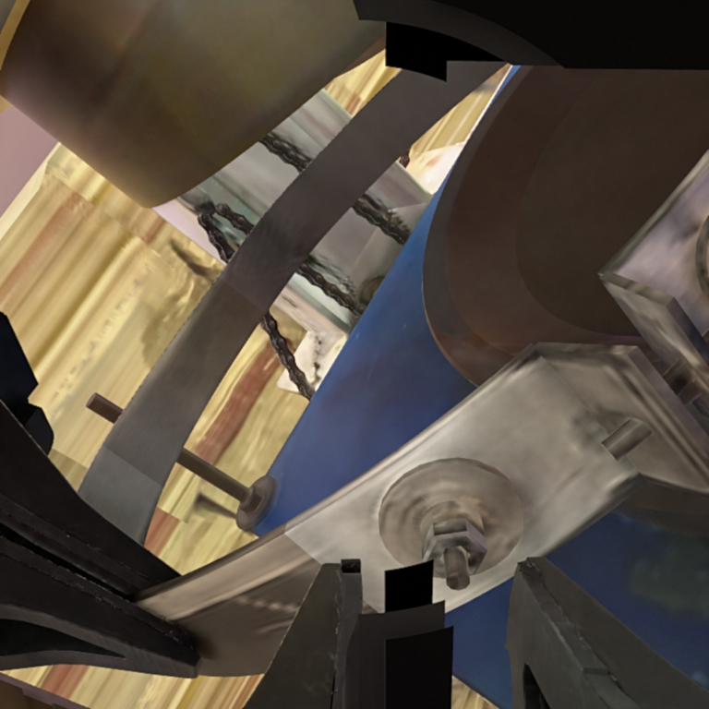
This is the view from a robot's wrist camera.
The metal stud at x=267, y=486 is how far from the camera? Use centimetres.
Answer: 45.4 centimetres
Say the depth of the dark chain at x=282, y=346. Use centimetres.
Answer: 49.9 centimetres
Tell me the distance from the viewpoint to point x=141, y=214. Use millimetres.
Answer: 1346 millimetres
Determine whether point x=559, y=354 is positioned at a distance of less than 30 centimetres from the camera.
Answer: yes
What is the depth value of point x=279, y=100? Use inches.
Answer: 4.9 inches
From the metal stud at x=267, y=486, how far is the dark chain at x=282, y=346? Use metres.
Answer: 0.094 metres
